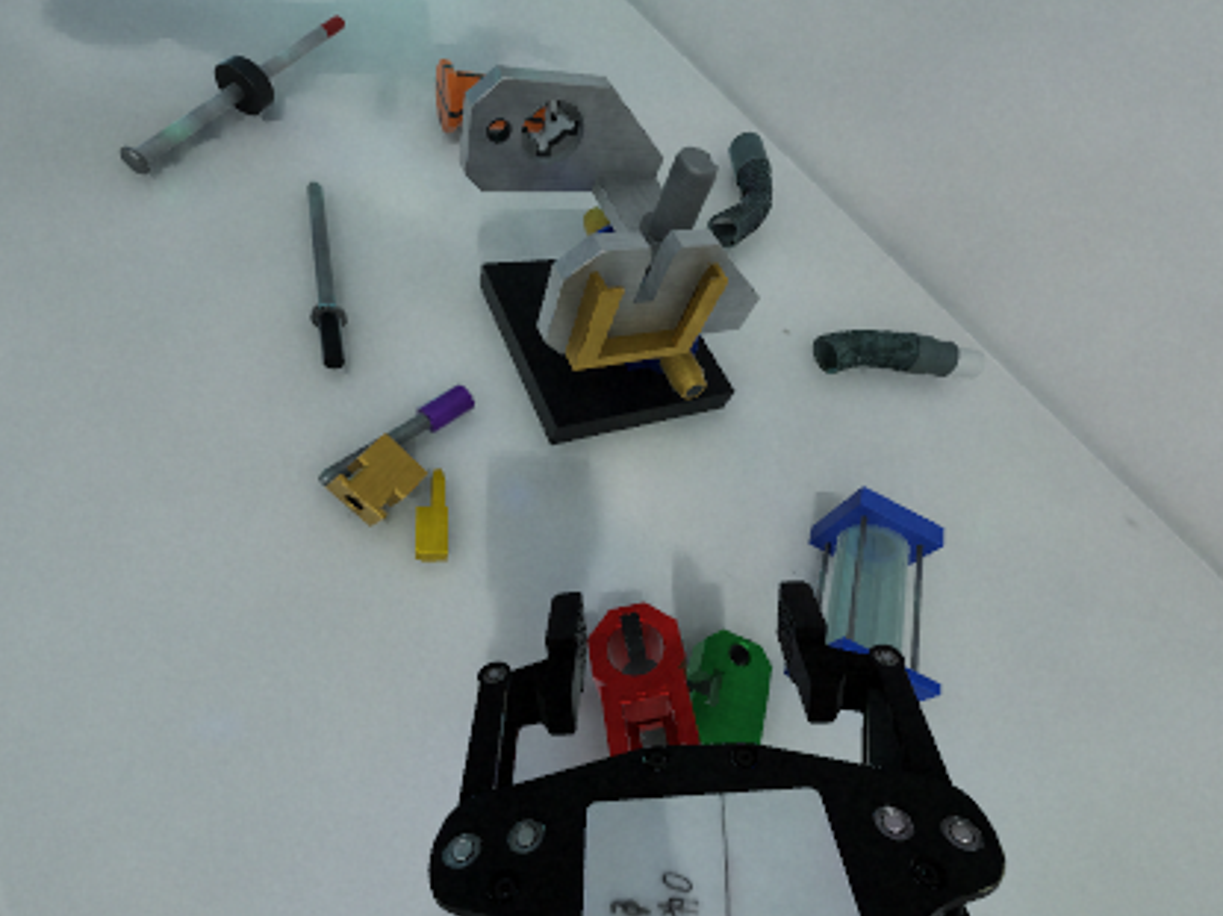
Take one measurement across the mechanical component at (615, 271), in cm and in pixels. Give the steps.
Physical size ~ 15.9 cm
Endpoints: (572, 73), (648, 423)
Size in pixels = sqrt((648 - 572)**2 + (423 - 73)**2) = 358 px
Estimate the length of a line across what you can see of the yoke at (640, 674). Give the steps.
Physical size ~ 4.8 cm
Endpoints: (628, 607), (650, 729)
Size in pixels = sqrt((650 - 628)**2 + (729 - 607)**2) = 124 px
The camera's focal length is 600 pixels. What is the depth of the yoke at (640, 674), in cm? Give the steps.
Distance = focal length * physical size / size in pixels = 600 * 4.8 / 124 = 23.2 cm
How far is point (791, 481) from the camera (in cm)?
34.1
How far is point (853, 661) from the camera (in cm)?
13.8
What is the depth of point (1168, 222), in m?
0.383
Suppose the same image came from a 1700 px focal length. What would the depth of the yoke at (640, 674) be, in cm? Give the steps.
Distance = focal length * physical size / size in pixels = 1700 * 4.8 / 124 = 65.8 cm
